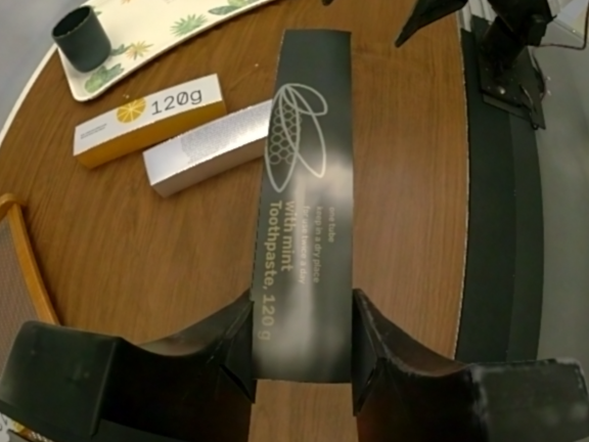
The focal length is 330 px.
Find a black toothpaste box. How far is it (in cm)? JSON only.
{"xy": [314, 308], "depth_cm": 11.6}
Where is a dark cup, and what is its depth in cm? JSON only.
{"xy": [78, 29], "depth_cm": 26.6}
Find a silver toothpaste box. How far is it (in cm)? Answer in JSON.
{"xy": [186, 157], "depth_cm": 29.3}
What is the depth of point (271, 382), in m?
0.292
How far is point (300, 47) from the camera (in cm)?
15.0
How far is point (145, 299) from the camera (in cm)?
29.7
